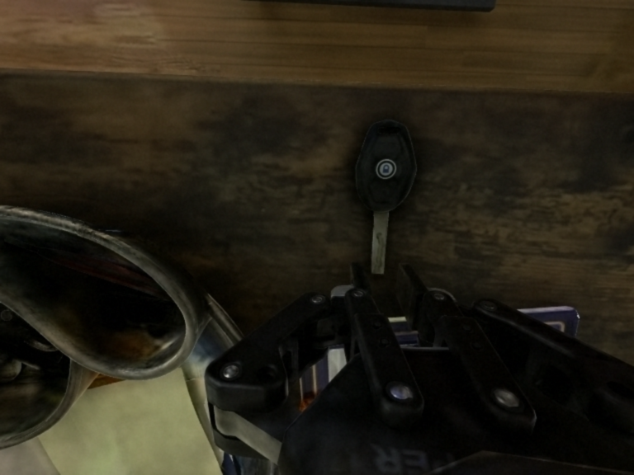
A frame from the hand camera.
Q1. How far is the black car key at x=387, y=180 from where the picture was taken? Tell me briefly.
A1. The camera is 6.1in from the black car key at x=387, y=180.

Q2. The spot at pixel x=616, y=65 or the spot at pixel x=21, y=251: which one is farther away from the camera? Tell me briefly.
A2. I'd go with the spot at pixel x=616, y=65.

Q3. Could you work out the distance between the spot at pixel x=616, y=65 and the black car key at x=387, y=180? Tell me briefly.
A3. Roughly 46.4in in a straight line.

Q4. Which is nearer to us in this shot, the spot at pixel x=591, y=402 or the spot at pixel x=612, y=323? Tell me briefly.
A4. Pretty sure it's the spot at pixel x=591, y=402.

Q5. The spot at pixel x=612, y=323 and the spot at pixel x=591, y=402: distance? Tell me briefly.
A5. approx 6.7in

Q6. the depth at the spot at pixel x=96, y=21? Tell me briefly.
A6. The camera is 31.1in from the spot at pixel x=96, y=21.

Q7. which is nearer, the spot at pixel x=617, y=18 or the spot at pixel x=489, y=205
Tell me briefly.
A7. The nearer one is the spot at pixel x=489, y=205.

